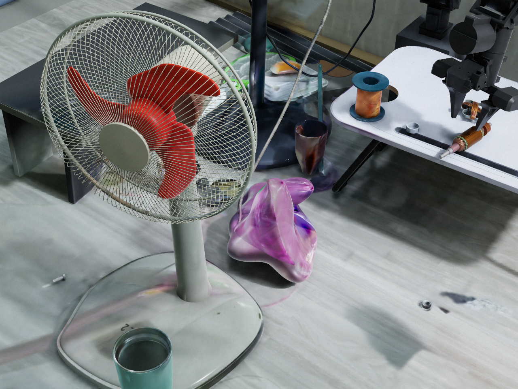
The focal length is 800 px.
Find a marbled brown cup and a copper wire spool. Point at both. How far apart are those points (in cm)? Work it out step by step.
Marbled brown cup: pixel (309, 138), depth ≈ 184.2 cm
Copper wire spool: pixel (367, 90), depth ≈ 160.6 cm
Difference across the image ≈ 12.8 cm
Depth difference = 184.2 - 160.6 = 23.6 cm
Straight-line distance = sqrt(difference across the image^2 + depth difference^2) = sqrt(12.8^2 + 23.6^2) = 26.8 cm
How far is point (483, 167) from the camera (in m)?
1.534
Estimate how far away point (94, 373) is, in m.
1.432
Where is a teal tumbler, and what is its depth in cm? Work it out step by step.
Pixel: (137, 368)
Opposite edges: (113, 357), (171, 357)
Size in pixels = 171 - 113 = 58 px
Real size ≈ 9.0 cm
Distance = focal length * real size / size in pixels = 800 * 9.0 / 58 = 124.1 cm
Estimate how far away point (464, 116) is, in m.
1.650
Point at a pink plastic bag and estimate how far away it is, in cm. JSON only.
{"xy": [274, 236], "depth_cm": 150.2}
